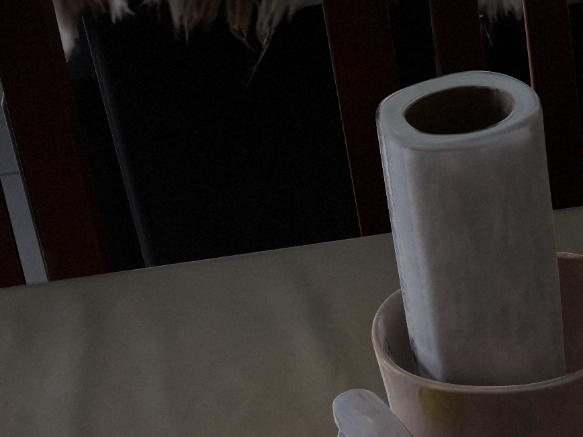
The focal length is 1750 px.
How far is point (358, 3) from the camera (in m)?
1.121
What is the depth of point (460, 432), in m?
0.756
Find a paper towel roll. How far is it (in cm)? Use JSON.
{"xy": [502, 239], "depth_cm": 73.7}
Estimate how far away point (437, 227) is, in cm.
73.6
